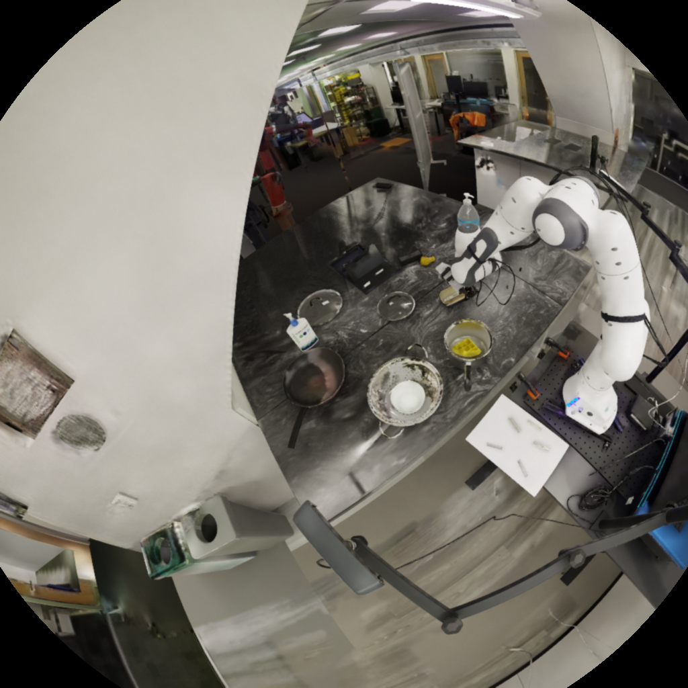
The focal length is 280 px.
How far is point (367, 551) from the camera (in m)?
0.394
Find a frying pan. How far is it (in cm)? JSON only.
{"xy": [320, 379], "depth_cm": 113.2}
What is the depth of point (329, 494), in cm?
85.6
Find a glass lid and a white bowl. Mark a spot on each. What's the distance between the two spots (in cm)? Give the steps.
Glass lid: at (397, 300), depth: about 120.6 cm
White bowl: at (402, 394), depth: about 96.4 cm
Difference in the image plane: about 36.5 cm
Depth difference = 120.6 - 96.4 = 24.2 cm
Total distance = sqrt(difference in the image plane^2 + depth difference^2) = sqrt(36.5^2 + 24.2^2) = 43.8 cm
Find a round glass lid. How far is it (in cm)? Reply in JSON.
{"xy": [331, 305], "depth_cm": 132.6}
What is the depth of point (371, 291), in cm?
133.1
